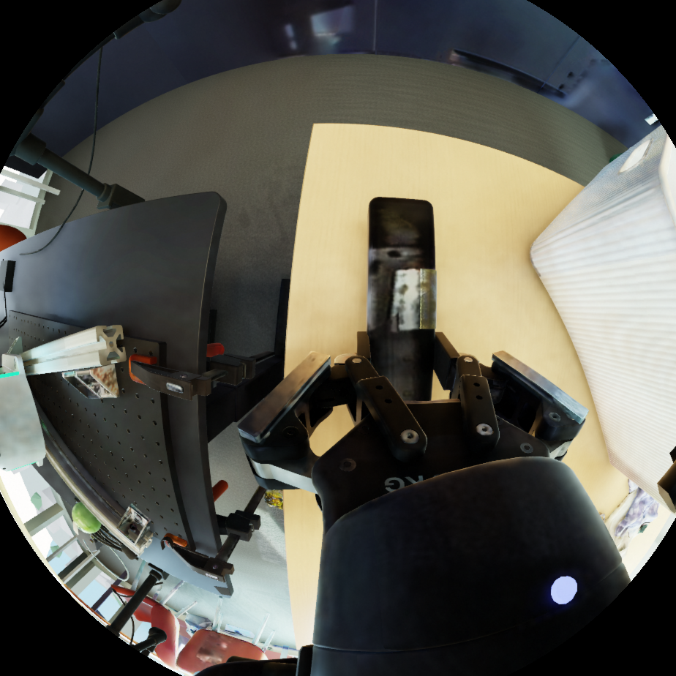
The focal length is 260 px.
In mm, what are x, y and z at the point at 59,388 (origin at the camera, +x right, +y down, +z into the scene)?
(-439, 83, 238)

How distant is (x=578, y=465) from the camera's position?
0.669 ft

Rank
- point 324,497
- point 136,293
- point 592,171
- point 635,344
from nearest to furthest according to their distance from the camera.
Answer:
point 324,497, point 635,344, point 136,293, point 592,171

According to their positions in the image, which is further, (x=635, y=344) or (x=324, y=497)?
(x=635, y=344)

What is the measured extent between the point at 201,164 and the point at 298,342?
49.87 inches

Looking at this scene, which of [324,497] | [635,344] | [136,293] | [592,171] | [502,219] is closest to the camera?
[324,497]

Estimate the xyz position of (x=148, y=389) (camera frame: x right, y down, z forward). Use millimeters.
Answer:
(-199, 55, 220)

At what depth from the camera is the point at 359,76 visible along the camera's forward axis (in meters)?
0.850

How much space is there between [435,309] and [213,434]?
412 mm

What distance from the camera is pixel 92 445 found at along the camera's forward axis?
0.238m

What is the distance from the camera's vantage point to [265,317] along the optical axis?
3.168 feet

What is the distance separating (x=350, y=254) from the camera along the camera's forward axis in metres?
0.208

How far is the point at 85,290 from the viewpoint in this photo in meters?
0.234

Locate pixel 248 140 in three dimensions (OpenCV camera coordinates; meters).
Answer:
(-0.422, -0.910, 0.916)

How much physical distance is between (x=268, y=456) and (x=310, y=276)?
0.160 metres

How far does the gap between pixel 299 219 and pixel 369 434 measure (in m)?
0.188

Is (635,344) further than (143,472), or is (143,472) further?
(143,472)

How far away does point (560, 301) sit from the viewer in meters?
0.182

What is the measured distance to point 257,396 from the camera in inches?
24.36

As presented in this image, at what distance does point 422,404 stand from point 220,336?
1.023m

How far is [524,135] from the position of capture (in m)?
0.811

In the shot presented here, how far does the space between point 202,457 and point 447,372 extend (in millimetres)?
255

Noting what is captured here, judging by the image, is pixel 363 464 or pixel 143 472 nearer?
pixel 363 464
